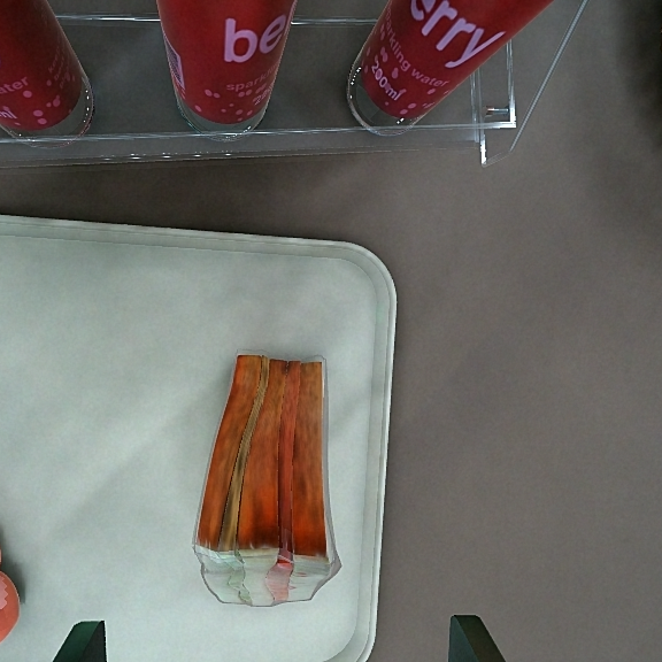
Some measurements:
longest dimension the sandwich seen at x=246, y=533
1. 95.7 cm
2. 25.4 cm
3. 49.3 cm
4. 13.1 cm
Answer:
4
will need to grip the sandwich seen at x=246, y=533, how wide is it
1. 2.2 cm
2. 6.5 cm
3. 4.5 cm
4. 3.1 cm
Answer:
3
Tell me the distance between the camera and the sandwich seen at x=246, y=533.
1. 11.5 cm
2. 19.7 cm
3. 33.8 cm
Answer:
1
